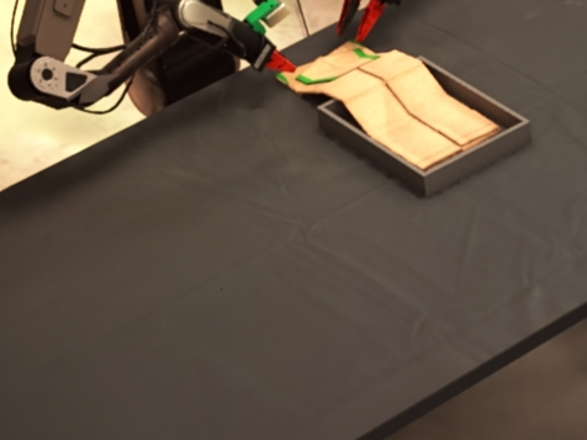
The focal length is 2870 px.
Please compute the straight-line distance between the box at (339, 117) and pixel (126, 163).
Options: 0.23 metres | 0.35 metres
0.35 metres
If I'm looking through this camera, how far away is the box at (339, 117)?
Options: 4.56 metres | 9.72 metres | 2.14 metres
4.56 metres
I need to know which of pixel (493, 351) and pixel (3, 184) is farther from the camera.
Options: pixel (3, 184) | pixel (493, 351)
pixel (3, 184)
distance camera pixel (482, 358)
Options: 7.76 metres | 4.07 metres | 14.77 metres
4.07 metres
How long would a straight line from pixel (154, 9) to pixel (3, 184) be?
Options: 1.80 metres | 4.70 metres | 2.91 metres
1.80 metres
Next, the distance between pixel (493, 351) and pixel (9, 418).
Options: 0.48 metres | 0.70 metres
0.70 metres
